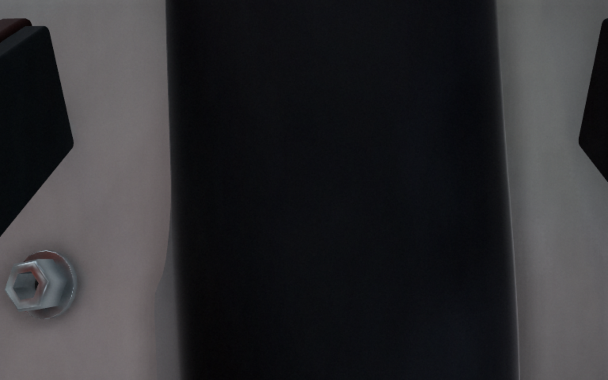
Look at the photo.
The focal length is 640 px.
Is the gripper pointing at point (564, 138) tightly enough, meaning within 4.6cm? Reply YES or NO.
NO
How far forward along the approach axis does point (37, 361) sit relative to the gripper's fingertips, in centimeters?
2.5cm
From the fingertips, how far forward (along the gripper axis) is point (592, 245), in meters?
0.016m
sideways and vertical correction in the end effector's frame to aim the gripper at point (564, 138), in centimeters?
5.5cm to the right / 2.8cm down
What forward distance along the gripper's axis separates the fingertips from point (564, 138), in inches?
1.2in
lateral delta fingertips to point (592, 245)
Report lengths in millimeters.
60mm to the right
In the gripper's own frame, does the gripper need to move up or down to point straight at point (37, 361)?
down
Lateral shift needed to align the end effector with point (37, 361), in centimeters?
7.8cm to the left
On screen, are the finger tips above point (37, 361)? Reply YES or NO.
YES
